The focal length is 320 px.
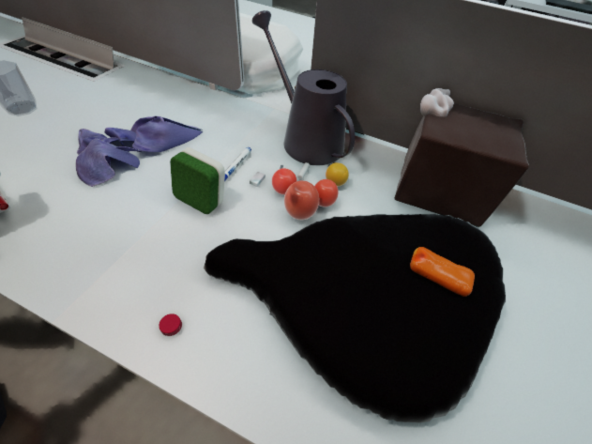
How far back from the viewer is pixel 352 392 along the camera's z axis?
41.6cm

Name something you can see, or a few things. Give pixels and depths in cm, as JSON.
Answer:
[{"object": "dark watering can", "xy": [322, 97], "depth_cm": 65.0}, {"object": "purple cloth", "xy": [91, 167], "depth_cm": 66.0}, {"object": "hatch cover", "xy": [85, 52], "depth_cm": 100.8}, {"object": "clear grey mug", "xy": [9, 94], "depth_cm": 76.4}, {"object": "dark brown box", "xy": [454, 160], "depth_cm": 57.7}, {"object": "black bag", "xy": [411, 375], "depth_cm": 41.0}]

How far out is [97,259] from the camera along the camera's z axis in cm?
56.8

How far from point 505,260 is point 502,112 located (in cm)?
30.3

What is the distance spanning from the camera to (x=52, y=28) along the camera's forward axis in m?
1.02

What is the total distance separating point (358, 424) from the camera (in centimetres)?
42.8

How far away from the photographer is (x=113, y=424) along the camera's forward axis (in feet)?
3.41

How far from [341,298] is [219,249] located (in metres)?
0.21

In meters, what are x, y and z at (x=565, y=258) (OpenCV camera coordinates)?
(0.545, 0.074, 0.628)

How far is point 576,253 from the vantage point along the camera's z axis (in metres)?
0.64

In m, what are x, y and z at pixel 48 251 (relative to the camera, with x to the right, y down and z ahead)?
(-0.430, 0.051, 0.573)

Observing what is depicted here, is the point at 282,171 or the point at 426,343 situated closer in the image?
the point at 426,343

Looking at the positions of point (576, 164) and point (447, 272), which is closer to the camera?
point (447, 272)

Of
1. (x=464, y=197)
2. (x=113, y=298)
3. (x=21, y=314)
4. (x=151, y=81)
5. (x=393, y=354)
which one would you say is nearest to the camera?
(x=393, y=354)

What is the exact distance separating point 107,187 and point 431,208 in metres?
0.68

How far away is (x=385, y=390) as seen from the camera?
0.40 meters

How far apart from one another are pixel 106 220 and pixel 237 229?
249mm

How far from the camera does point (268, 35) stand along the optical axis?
2.550 ft
